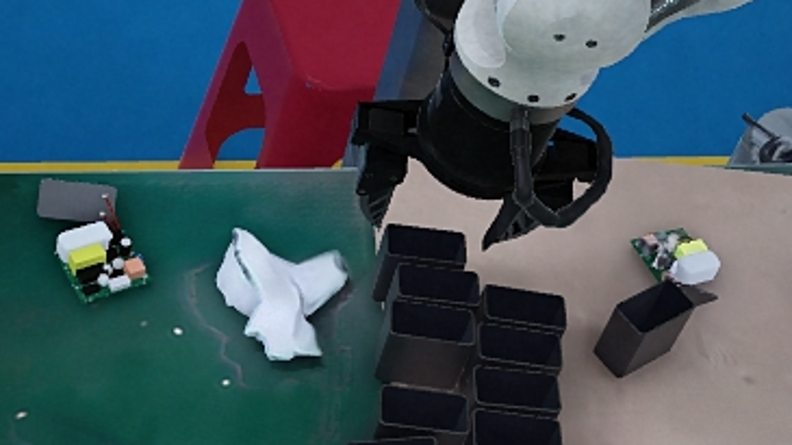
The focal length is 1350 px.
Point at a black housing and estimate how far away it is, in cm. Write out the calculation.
Pixel: (391, 252)
Edges: (373, 262), (465, 262)
Span in pixels = 465 − 373 = 92 px
True span ≈ 6.3 cm
Distance from the camera = focal length × true span ÷ span in pixels = 1350 × 6.3 ÷ 92 = 92.4 cm
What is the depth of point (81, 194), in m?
0.90
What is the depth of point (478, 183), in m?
0.76
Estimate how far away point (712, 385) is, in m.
0.93
